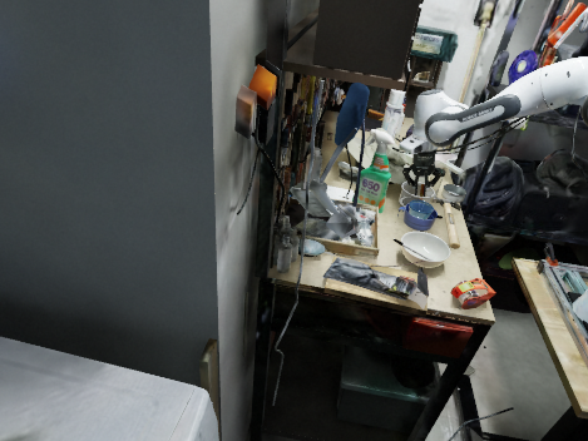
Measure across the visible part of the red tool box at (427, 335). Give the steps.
Actual size ≈ 17.1 cm
Edge pixels: (401, 331), (466, 343)
Size in pixels = sqrt((466 - 401)^2 + (343 - 331)^2) = 66 px
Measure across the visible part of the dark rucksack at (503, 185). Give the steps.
Actual size ≈ 29.8 cm
Edge pixels: (490, 216), (514, 161)
Size in pixels = sqrt((514 - 490)^2 + (216 - 161)^2) = 60 px
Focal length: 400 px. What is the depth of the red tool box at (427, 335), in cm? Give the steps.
Distance from the camera = focal length * actual size / size in pixels = 400 * 17.1 / 66 = 103.6 cm
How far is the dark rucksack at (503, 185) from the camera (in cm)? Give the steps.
Distance from the camera = focal length * actual size / size in pixels = 400 * 29.8 / 60 = 198.7 cm
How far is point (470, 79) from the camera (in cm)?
216.5
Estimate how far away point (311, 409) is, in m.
1.550
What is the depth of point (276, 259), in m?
1.058
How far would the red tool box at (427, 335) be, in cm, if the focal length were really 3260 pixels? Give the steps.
Distance from the camera = focal length * actual size / size in pixels = 3260 * 17.1 / 66 = 844.6 cm
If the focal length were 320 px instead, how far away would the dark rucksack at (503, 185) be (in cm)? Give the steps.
Distance from the camera = focal length * actual size / size in pixels = 320 * 29.8 / 60 = 158.9 cm
